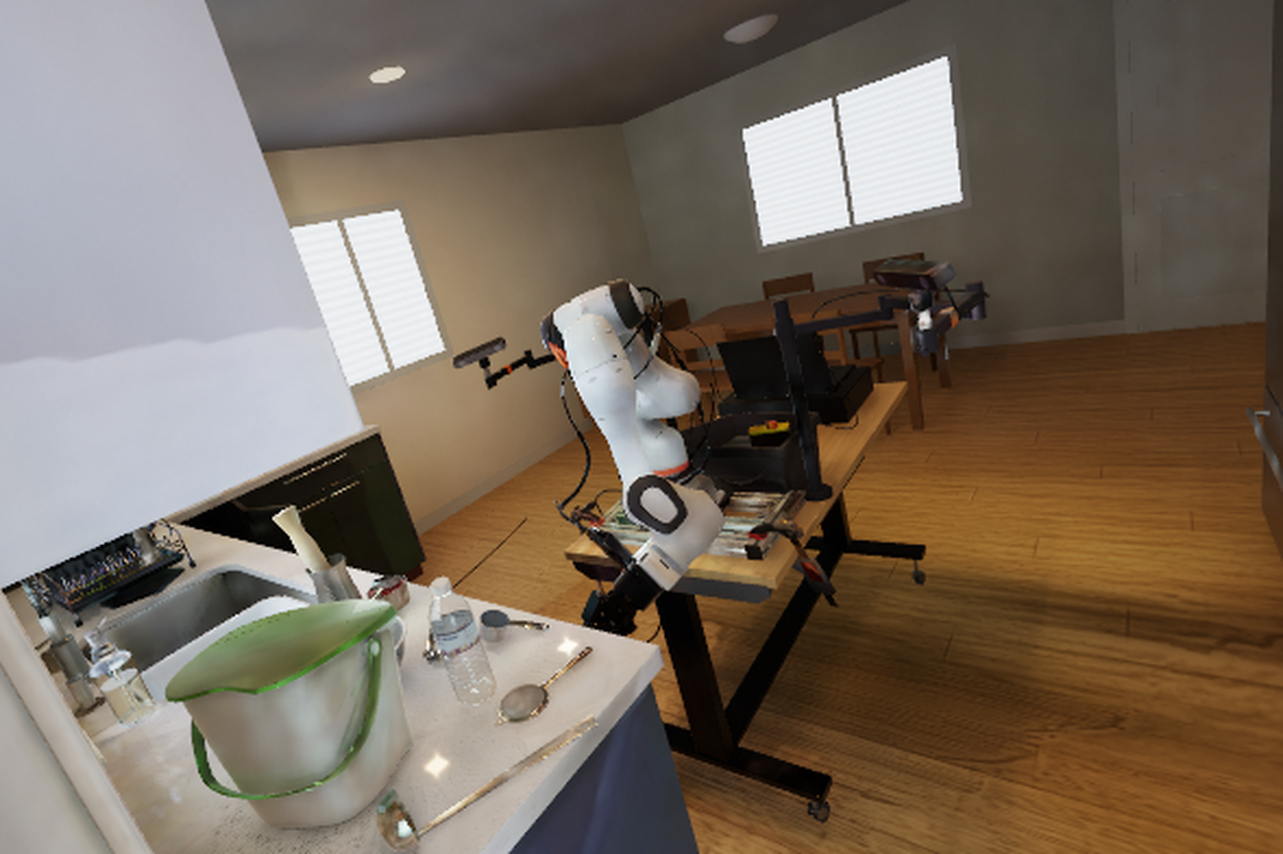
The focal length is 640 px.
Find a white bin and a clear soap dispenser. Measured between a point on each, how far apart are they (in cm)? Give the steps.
White bin: at (308, 737), depth ~ 76.8 cm
Clear soap dispenser: at (112, 663), depth ~ 115.0 cm
Offset in the image plane ~ 51.0 cm
Depth offset = 115.0 - 76.8 = 38.2 cm
Distance = sqrt(offset in the image plane**2 + depth offset**2) = sqrt(51.0**2 + 38.2**2) = 63.7 cm
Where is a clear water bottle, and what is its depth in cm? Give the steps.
Position in the image: (469, 685)
Edge pixels: (442, 595), (479, 703)
Size in pixels = sqrt((479 - 442)**2 + (703 - 595)**2) = 114 px
Real size ~ 17.8 cm
Depth = focal length * real size / size in pixels = 640 * 17.8 / 114 = 99.9 cm
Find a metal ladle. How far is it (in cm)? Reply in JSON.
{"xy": [399, 822], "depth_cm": 72.4}
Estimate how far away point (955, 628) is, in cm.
213.3
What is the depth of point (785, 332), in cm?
150.5
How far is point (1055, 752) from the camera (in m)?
1.628
